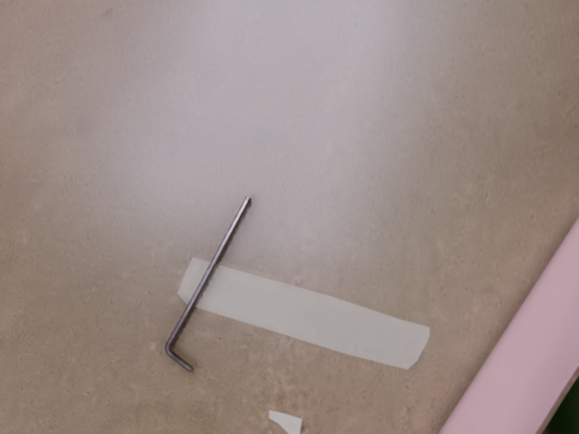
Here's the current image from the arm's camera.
How much distance separates the camera from point 435,291 (inches)?

~11.4 inches

How much distance separates the camera from the thin metal rod at 209,270 (inches)?

~11.6 inches

How much distance separates the camera from point 447,166 (inches)?

~11.8 inches

How much distance separates the camera from point 516,101 (inches)?

~12.0 inches

How much distance separates the camera from point 188,212 (inches)?

~12.0 inches

How much distance separates the camera from point 42,422 (inches)?

~11.4 inches

Any idea how far point 435,291 is from the thin metal rod at 209,270 (inches)?

~4.5 inches

Check whether the distance from the camera to point 58,35 exceeds 22 inches. Write 1 for yes and 0 for no.

0

